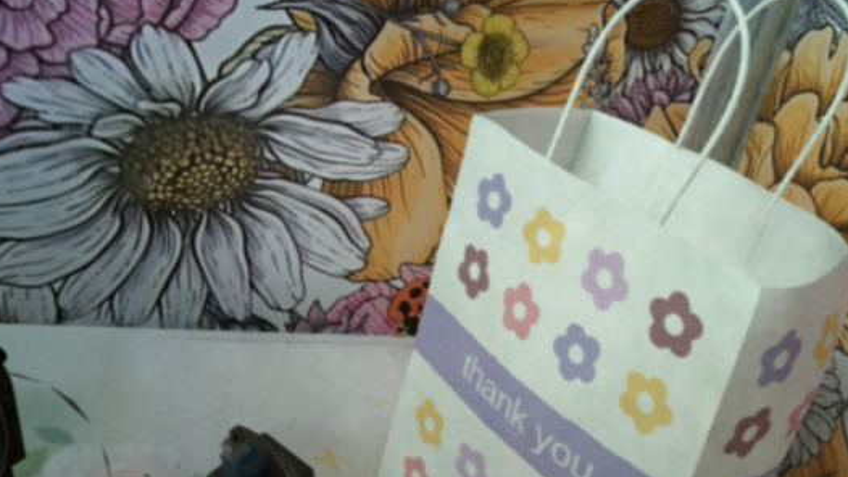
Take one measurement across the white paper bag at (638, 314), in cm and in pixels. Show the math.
True span ≈ 22.7 cm
Edges: (435, 261), (828, 365)
Apparent span = √((828 - 435)² + (365 - 261)²) = 407 px
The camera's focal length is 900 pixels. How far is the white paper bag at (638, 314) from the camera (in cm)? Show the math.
Depth = focal length · true span / apparent span = 900 · 22.7 / 407 = 50.2 cm
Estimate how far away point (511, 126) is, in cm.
52.3
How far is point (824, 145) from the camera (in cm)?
73.3
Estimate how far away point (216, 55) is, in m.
0.66
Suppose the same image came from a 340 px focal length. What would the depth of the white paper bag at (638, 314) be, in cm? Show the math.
Depth = focal length · true span / apparent span = 340 · 22.7 / 407 = 19.0 cm
